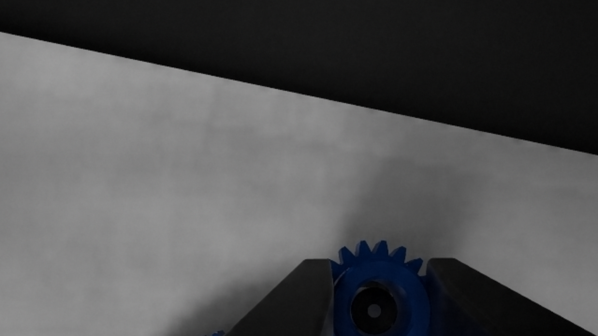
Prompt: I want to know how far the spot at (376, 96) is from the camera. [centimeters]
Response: 15.0 centimeters.

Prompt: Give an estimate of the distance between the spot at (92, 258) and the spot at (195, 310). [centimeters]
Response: 2.2 centimeters.

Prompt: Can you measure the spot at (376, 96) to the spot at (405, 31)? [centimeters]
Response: 1.6 centimeters.

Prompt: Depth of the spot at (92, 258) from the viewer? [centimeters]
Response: 13.8 centimeters.

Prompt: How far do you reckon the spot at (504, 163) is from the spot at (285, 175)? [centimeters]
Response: 4.3 centimeters.

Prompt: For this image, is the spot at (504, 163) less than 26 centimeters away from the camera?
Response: Yep.

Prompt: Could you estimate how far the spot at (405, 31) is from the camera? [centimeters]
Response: 15.2 centimeters.

